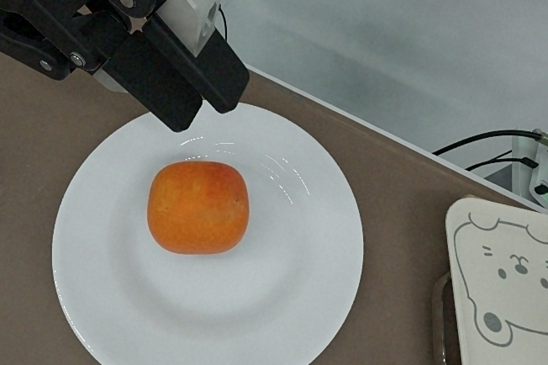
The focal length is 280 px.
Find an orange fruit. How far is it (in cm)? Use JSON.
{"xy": [178, 199], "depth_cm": 16.5}
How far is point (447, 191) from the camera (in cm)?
28.7
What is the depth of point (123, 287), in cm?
19.4
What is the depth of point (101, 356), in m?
0.163
